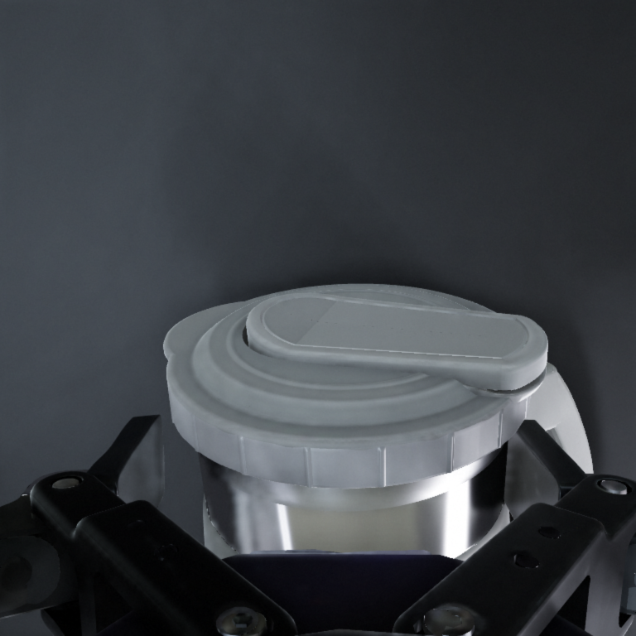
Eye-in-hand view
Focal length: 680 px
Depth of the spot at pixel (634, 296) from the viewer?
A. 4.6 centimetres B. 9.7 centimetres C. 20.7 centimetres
C
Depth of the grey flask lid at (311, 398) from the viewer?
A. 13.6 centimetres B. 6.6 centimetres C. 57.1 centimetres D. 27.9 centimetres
A
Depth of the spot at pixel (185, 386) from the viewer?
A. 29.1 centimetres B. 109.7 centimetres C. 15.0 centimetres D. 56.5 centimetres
C
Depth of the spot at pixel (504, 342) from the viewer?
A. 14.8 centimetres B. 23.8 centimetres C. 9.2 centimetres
A
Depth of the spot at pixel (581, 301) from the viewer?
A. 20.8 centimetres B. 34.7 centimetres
A
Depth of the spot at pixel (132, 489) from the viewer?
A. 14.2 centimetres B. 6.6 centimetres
A
